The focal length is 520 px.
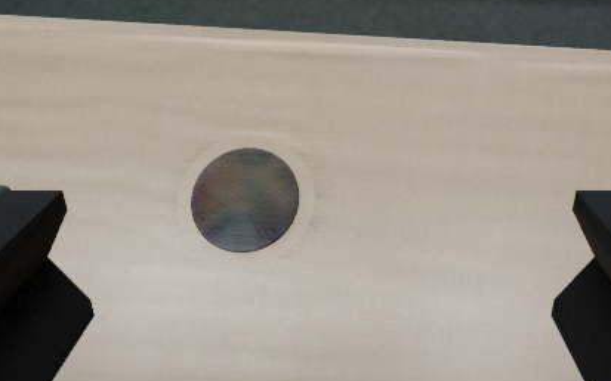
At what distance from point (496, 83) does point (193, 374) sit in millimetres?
180

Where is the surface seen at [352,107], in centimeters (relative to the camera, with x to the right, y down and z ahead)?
(2.2, -3.9, 23.8)

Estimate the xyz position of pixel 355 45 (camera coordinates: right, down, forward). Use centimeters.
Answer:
(2.5, -7.1, 24.7)

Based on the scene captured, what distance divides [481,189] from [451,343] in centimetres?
6.5

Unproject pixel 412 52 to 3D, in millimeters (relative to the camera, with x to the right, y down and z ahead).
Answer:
(51, -67, 243)

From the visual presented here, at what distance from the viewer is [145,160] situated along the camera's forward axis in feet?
0.790

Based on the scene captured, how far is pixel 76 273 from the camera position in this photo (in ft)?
0.752

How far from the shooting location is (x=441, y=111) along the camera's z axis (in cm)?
23.3

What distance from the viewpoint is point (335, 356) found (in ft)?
0.684

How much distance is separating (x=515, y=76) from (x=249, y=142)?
12.8 centimetres

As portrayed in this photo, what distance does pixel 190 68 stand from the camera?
0.828ft

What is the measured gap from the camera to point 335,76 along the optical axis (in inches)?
9.59

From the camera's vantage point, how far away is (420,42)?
24.4 centimetres

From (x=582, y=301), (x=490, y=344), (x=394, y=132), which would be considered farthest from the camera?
(x=394, y=132)

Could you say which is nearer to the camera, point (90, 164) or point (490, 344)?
point (490, 344)

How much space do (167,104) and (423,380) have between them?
0.539 feet

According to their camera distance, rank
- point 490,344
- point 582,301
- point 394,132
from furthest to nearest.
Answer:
point 394,132 → point 490,344 → point 582,301

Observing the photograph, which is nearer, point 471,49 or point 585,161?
point 585,161

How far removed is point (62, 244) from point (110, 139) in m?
0.050

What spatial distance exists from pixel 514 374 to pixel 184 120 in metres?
0.176

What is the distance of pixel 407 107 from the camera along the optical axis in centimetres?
23.5

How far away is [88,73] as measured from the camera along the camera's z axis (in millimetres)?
257
